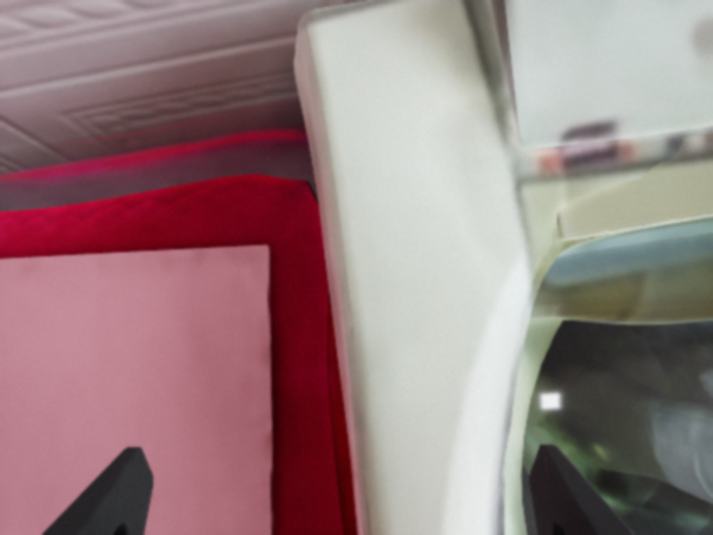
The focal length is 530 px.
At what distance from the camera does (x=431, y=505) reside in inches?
8.21

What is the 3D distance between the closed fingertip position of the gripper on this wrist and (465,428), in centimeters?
10.6

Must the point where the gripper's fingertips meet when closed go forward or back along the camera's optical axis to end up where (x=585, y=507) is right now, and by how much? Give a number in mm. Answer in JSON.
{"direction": "back", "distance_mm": 25}

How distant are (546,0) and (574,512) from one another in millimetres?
200

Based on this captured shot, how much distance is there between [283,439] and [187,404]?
2.48 inches

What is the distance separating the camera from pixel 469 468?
0.212m

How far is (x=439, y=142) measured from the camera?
230mm

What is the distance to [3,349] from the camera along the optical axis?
0.340 metres

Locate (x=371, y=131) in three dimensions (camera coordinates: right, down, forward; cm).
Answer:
(0.6, -6.0, 23.3)

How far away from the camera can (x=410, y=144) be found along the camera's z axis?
23.0 cm

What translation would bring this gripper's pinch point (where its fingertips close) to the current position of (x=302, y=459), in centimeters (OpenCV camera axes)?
(-2.9, 7.5, 20.7)

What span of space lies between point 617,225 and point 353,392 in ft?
0.430

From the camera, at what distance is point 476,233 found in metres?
0.222

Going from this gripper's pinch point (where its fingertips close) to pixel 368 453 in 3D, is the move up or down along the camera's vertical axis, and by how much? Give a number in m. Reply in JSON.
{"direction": "down", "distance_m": 0.031}

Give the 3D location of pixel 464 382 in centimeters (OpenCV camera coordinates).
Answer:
(4.4, 4.7, 21.4)

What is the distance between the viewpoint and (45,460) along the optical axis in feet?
1.079

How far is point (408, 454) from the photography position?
0.210 metres

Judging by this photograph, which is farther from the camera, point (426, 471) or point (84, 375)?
point (84, 375)

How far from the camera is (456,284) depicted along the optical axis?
218 mm

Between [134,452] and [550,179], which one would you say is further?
[550,179]

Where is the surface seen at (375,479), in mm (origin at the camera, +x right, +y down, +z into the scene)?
(7, 85, 210)

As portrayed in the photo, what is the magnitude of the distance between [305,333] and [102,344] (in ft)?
0.423

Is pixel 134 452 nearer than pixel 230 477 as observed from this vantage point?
Yes

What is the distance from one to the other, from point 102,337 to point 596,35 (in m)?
0.319

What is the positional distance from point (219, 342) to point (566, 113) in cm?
23.2

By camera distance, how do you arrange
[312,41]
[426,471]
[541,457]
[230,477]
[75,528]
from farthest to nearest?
1. [230,477]
2. [312,41]
3. [426,471]
4. [541,457]
5. [75,528]

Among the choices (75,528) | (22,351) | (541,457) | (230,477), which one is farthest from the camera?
(22,351)
